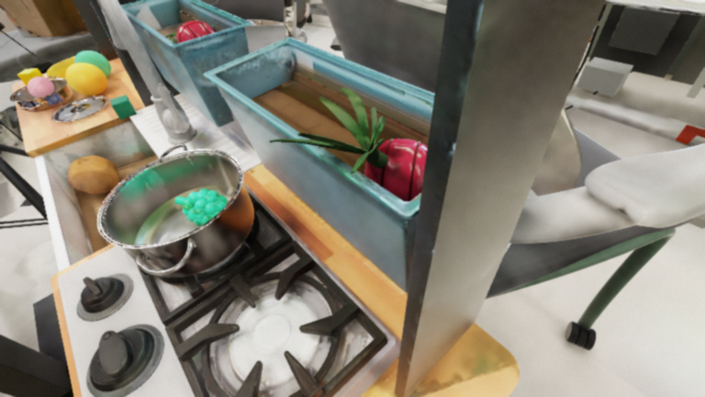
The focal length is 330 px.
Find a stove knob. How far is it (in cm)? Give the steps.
Location: (117, 355)
Endpoints: (97, 349), (144, 369)
Apparent span = sqrt((144 - 97)**2 + (369 - 349)**2) = 51 px
True span ~ 4.0 cm
Distance = focal length * true span / apparent span = 330 * 4.0 / 51 = 25.9 cm
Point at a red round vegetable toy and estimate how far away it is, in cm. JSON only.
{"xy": [400, 166], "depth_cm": 20.2}
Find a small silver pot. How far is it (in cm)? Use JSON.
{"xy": [63, 90], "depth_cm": 66.5}
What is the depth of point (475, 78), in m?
0.08
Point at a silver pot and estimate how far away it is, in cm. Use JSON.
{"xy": [147, 220], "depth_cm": 34.3}
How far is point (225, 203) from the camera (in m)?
0.34
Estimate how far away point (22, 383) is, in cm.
69.7
